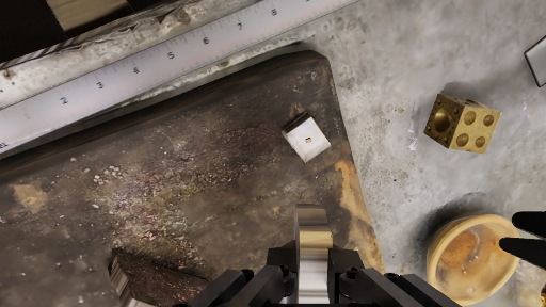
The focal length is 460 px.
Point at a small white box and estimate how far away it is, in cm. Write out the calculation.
Pixel: (298, 128)
Edges: (293, 121), (318, 154)
Apparent span = √((318 − 293)² + (154 − 121)²) = 41 px
Real span ≈ 3.1 cm
Depth = focal length × real span / apparent span = 460 × 3.1 / 41 = 34.8 cm
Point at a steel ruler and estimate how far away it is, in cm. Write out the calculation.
Pixel: (219, 44)
Edges: (164, 40), (180, 76)
Apparent span = √((180 − 164)² + (76 − 40)²) = 39 px
Real span ≈ 2.6 cm
Depth = focal length × real span / apparent span = 460 × 2.6 / 39 = 30.7 cm
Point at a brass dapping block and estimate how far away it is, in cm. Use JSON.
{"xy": [450, 127], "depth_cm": 36.0}
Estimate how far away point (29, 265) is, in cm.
31.7
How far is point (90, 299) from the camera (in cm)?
33.8
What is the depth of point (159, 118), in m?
0.298
